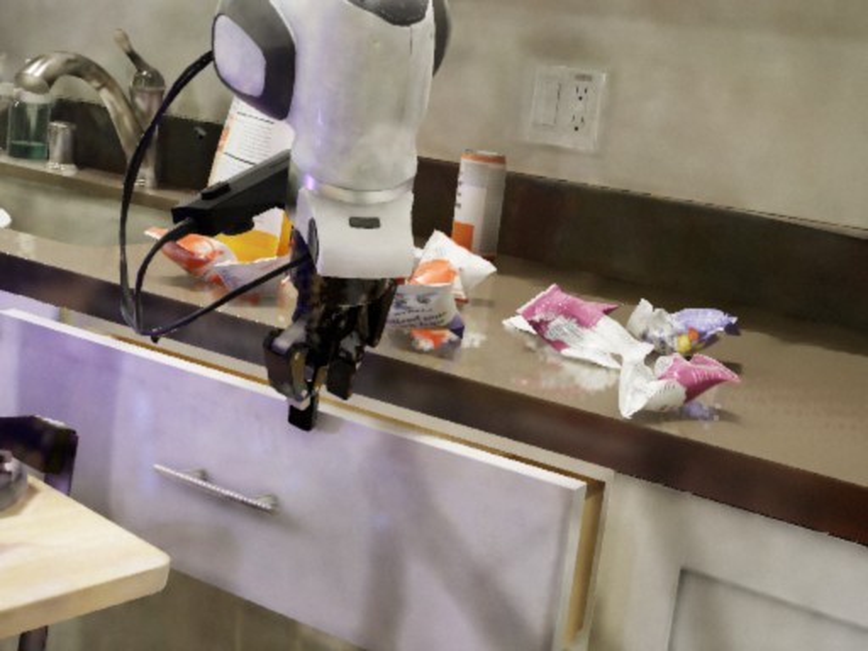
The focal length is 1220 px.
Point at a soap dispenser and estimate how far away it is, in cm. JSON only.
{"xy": [22, 117], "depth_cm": 199.3}
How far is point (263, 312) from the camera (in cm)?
111.1
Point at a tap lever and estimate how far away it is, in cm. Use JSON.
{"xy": [141, 78], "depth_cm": 181.8}
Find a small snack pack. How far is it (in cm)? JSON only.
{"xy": [673, 329], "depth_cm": 111.6}
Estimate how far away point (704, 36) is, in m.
1.477
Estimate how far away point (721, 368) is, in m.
0.952
